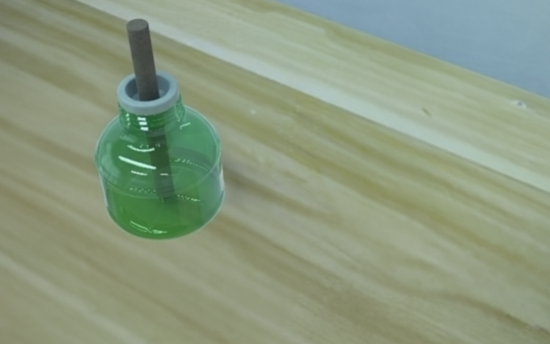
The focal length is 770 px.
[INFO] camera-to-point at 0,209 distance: 30.9 centimetres
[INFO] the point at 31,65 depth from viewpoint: 37.8 centimetres
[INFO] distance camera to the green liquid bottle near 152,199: 27.8 centimetres
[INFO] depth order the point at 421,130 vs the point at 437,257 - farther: The point at 421,130
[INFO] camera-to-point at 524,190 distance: 31.1 centimetres
